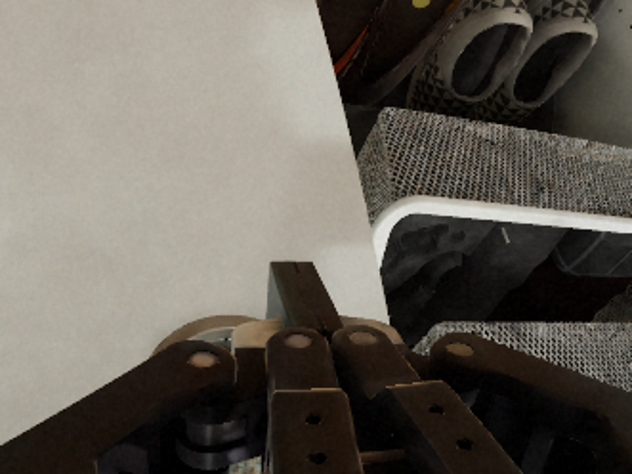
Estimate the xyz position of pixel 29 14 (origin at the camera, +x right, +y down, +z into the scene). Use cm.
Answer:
(-12.6, -10.0, 26.6)

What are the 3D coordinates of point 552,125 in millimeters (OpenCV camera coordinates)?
(339, -152, 899)

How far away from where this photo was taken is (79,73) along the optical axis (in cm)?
25.5

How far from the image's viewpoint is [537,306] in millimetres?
669

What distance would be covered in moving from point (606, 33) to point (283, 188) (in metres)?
0.734

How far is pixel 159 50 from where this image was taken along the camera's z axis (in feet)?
0.905

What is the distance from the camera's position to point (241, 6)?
31.1 centimetres

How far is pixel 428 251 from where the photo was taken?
50.3 centimetres

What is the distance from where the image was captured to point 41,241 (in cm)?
20.7

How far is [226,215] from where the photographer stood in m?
0.237

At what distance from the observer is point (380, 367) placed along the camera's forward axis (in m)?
0.117

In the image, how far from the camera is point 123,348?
0.197 meters

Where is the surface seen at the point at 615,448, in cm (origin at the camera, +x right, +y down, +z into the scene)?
(5.0, 3.4, 10.0)
